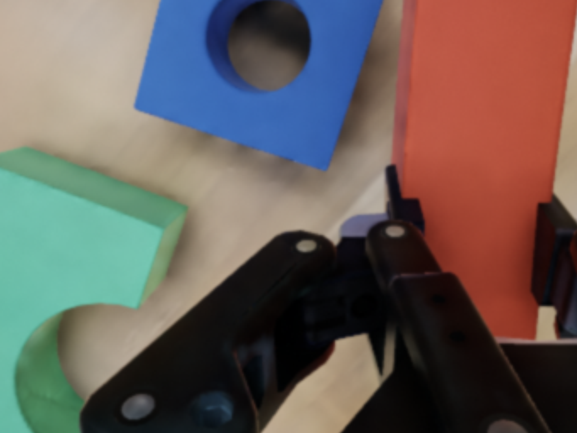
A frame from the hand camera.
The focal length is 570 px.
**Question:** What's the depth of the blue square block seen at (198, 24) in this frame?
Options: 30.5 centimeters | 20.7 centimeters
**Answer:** 20.7 centimeters

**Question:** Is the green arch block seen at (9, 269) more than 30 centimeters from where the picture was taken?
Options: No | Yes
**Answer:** No

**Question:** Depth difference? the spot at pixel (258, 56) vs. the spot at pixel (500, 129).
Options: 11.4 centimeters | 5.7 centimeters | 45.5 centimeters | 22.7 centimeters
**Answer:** 11.4 centimeters

